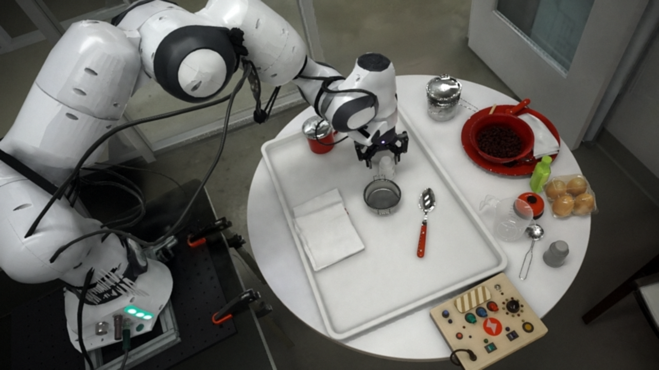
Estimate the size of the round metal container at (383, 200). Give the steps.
Physical size ≈ 9.9 cm
Opposite edges: (367, 185), (397, 207)
Apparent size = sqrt((397 - 367)^2 + (207 - 185)^2) = 37 px
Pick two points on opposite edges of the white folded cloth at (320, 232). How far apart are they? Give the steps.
Physical size ≈ 14.2 cm
Opposite edges: (301, 242), (350, 219)
Apparent size = sqrt((350 - 301)^2 + (242 - 219)^2) = 54 px
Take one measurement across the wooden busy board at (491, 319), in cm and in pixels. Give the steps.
Physical size ≈ 19.8 cm
Opposite edges: (446, 344), (526, 301)
Apparent size = sqrt((526 - 446)^2 + (344 - 301)^2) = 91 px
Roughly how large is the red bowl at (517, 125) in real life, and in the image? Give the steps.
Physical size ≈ 16.3 cm
Opposite edges: (470, 137), (534, 137)
Apparent size = 534 - 470 = 64 px
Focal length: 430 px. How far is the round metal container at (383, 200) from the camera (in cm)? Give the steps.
Distance = focal length * physical size / apparent size = 430 * 9.9 / 37 = 115.1 cm
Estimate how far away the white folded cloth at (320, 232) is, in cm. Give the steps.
Distance = focal length * physical size / apparent size = 430 * 14.2 / 54 = 113.1 cm
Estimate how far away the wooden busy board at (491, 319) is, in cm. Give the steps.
Distance = focal length * physical size / apparent size = 430 * 19.8 / 91 = 93.6 cm
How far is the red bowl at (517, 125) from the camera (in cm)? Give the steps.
Distance = focal length * physical size / apparent size = 430 * 16.3 / 64 = 109.5 cm
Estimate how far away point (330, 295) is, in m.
1.026
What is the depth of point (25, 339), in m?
0.921
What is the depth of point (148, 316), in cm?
83.7
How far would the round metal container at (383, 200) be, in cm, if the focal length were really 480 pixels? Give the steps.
Distance = focal length * physical size / apparent size = 480 * 9.9 / 37 = 128.4 cm
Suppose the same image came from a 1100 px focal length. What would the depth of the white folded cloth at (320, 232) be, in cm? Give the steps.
Distance = focal length * physical size / apparent size = 1100 * 14.2 / 54 = 289.3 cm
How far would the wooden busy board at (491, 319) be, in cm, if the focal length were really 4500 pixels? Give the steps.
Distance = focal length * physical size / apparent size = 4500 * 19.8 / 91 = 979.1 cm
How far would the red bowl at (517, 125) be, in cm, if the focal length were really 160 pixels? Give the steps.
Distance = focal length * physical size / apparent size = 160 * 16.3 / 64 = 40.8 cm
